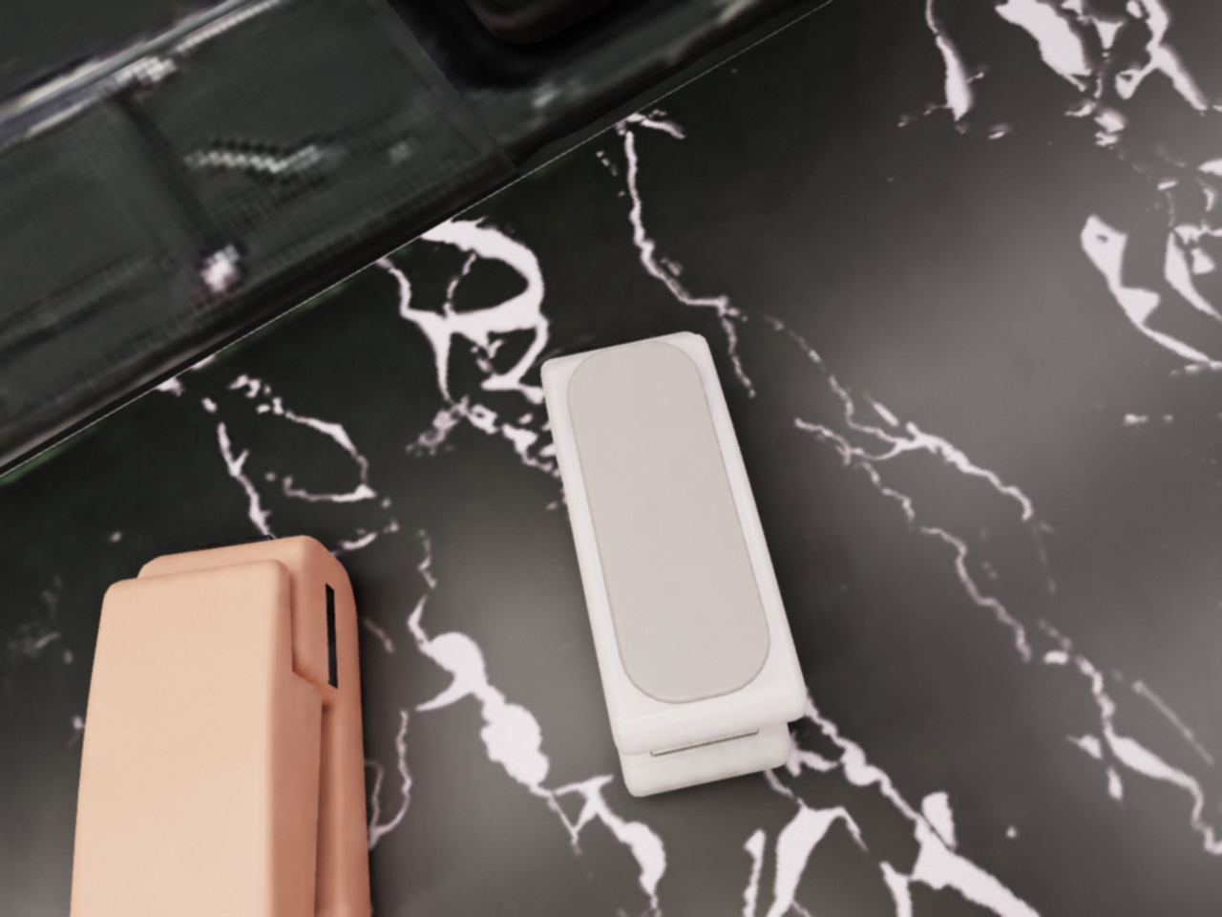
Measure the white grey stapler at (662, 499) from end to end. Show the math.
True span ~ 6.5 cm
Opposite edges: (628, 338), (723, 778)
Apparent span = sqrt((723 - 628)**2 + (778 - 338)**2) = 450 px
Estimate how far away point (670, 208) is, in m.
0.210
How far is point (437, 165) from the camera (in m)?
0.221
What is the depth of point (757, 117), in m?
0.217
